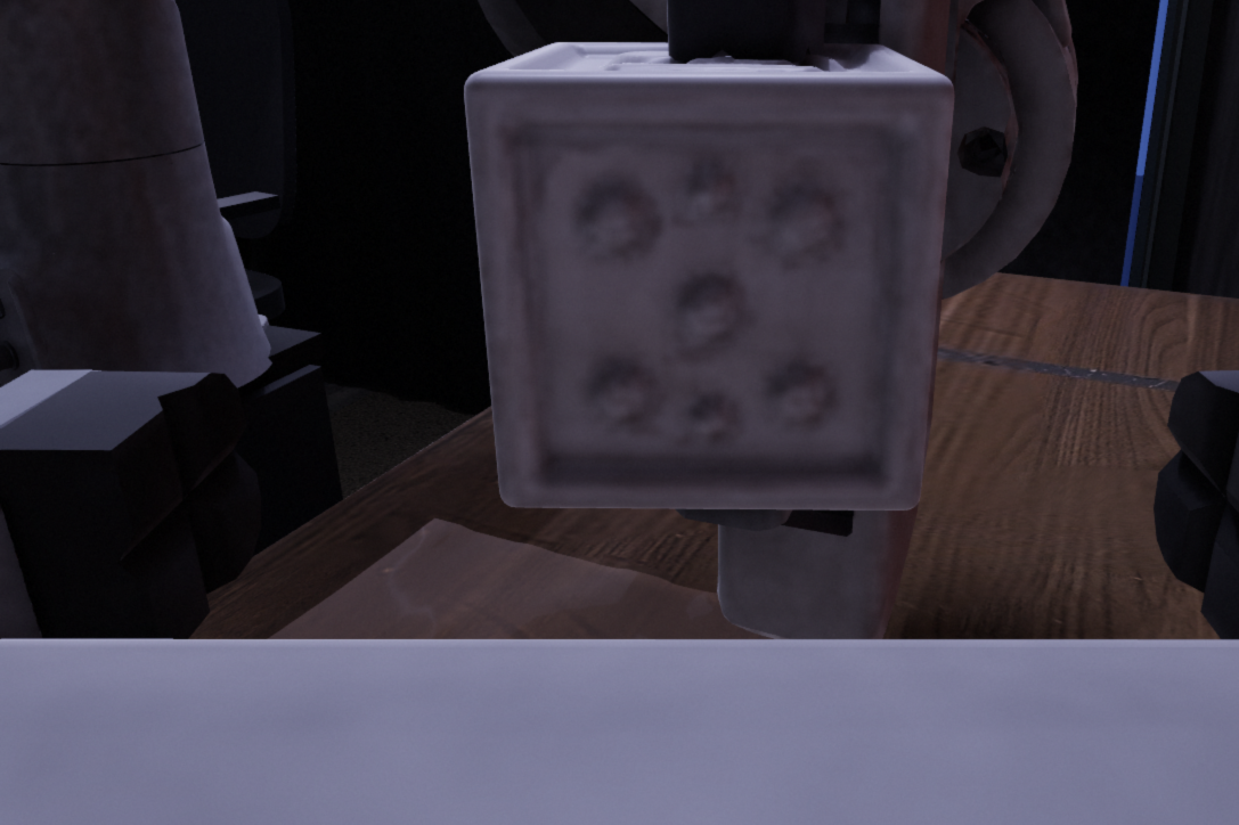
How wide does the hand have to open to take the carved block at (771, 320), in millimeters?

51 millimeters.

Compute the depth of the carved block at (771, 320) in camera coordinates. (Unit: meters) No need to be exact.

0.12 meters.

